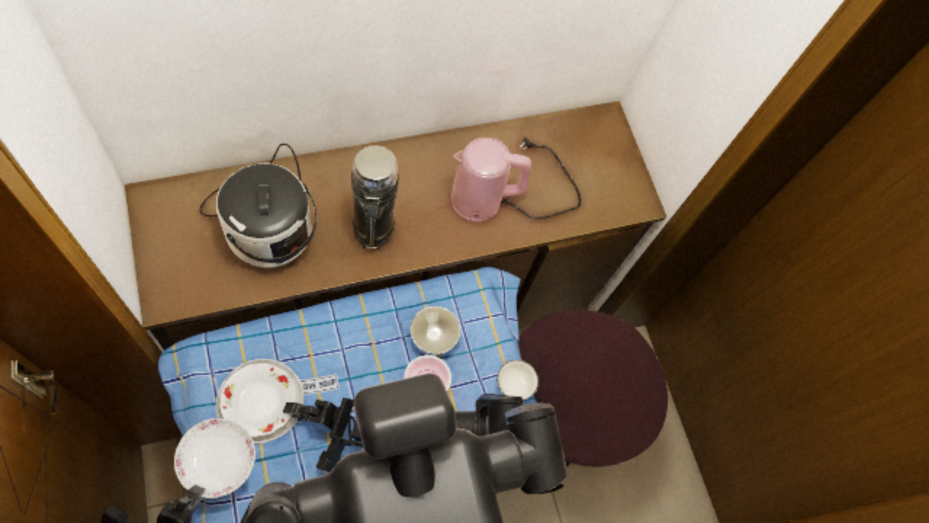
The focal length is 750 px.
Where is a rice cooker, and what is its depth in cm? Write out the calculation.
Position in the image: (279, 221)
Endpoints: (243, 168), (290, 261)
Apparent size = √((290 − 243)² + (261 − 168)²) = 104 px
Real size ≈ 25.9 cm
Depth = focal length × real size ÷ apparent size = 750 × 25.9 ÷ 104 = 186.8 cm
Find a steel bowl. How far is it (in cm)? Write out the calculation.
Position in the image: (439, 340)
Endpoints: (411, 331), (460, 331)
Apparent size = 460 − 411 = 49 px
Real size ≈ 12.8 cm
Depth = focal length × real size ÷ apparent size = 750 × 12.8 ÷ 49 = 195.9 cm
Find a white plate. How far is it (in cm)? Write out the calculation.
Position in the image: (259, 404)
Endpoints: (229, 378), (289, 418)
Apparent size = √((289 − 229)² + (418 − 378)²) = 72 px
Real size ≈ 18.0 cm
Depth = focal length × real size ÷ apparent size = 750 × 18.0 ÷ 72 = 187.5 cm
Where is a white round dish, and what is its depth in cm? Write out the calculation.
Position in the image: (225, 469)
Endpoints: (180, 440), (249, 474)
Apparent size = √((249 − 180)² + (474 − 440)²) = 77 px
Real size ≈ 17.6 cm
Depth = focal length × real size ÷ apparent size = 750 × 17.6 ÷ 77 = 171.4 cm
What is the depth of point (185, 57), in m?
1.652
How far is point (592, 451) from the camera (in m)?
2.031
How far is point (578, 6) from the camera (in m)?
1.874
